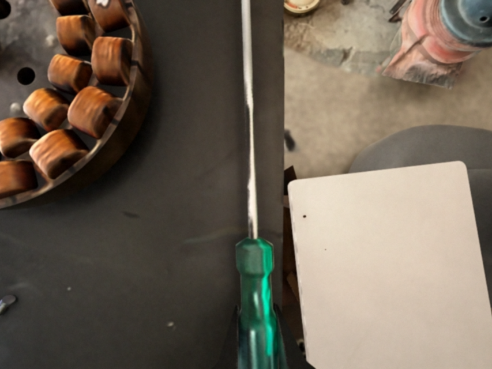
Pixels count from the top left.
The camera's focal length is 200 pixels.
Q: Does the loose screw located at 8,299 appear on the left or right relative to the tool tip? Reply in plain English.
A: I'm going with left.
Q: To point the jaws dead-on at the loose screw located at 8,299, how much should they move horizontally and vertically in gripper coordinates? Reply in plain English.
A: Move the gripper 14.8 cm left and 1.2 cm down.
